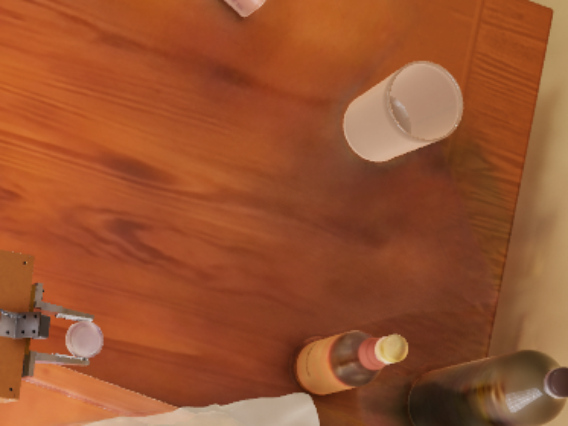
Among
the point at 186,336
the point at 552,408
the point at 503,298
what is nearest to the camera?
the point at 552,408

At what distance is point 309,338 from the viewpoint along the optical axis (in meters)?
2.607

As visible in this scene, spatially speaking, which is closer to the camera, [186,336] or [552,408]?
[552,408]

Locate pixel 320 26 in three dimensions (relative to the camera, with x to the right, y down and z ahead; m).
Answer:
(0.048, -0.245, 2.688)

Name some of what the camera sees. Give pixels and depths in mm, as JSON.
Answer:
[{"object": "sauce bottle", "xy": [344, 356], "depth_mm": 2453}, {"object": "dark bottle", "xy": [510, 384], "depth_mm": 2387}]

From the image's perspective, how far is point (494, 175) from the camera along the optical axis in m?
2.742

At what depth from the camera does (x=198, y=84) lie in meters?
2.612

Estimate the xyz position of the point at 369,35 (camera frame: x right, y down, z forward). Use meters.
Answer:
(0.113, -0.235, 2.711)

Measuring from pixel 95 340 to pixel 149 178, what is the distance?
0.404m

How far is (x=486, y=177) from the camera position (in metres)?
2.738

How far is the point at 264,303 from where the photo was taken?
2.593 m

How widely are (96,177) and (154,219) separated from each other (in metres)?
0.090

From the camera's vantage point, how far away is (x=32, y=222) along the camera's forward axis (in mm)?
2502

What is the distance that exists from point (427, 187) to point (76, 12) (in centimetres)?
51.7

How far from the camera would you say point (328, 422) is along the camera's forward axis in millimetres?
2597

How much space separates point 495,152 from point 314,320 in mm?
355

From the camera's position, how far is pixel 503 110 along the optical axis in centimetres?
276.4

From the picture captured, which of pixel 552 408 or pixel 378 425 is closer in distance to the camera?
pixel 552 408
